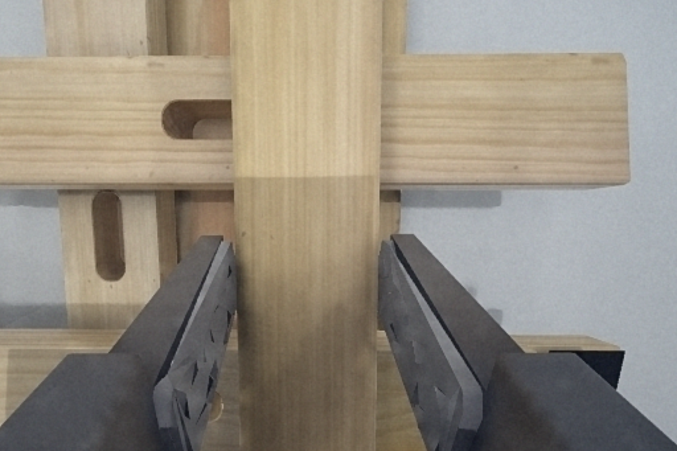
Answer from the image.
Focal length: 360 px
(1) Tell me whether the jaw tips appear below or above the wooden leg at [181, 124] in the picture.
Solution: below
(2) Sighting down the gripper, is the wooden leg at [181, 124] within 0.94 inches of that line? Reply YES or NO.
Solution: NO
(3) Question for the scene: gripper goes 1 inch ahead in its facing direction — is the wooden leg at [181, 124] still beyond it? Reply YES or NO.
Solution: YES
